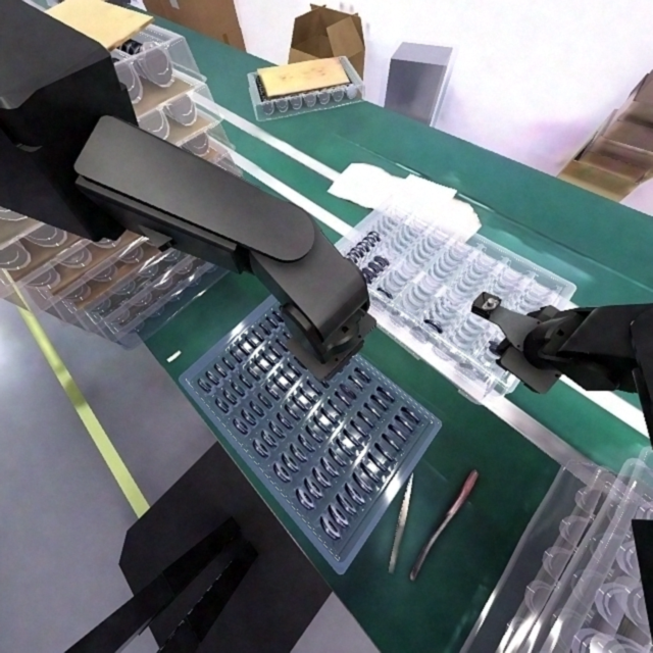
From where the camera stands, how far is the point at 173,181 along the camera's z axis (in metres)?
0.156

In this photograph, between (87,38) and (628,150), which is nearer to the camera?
(87,38)

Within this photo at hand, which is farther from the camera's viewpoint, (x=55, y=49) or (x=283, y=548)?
(x=283, y=548)

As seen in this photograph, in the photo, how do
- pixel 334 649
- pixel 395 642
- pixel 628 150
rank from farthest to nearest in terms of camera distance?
pixel 628 150 > pixel 334 649 > pixel 395 642

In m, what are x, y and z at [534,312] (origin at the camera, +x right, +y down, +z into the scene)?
(0.285, -0.019, 0.323)

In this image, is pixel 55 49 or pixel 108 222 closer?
pixel 55 49

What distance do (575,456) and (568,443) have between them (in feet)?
0.068

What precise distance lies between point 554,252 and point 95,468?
1931 mm

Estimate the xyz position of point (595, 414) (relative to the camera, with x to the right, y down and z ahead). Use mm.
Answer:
(493, 162, 431)

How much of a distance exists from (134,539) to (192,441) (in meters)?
0.378

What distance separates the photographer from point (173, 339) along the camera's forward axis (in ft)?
1.746

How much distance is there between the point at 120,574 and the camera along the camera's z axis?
3.104 feet

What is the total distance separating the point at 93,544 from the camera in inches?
38.99

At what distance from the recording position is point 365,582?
0.354 metres

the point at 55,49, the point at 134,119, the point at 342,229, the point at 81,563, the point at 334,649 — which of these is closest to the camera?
the point at 55,49

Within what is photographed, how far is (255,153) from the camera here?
0.802 meters

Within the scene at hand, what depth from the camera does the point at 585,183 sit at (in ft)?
4.035

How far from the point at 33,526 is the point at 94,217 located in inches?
66.59

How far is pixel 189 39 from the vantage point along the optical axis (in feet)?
4.047

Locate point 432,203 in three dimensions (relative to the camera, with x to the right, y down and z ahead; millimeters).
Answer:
(300, -349, 668)

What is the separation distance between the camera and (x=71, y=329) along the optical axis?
1419mm

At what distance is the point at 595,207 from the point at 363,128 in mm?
734

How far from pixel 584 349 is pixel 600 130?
1.817 metres
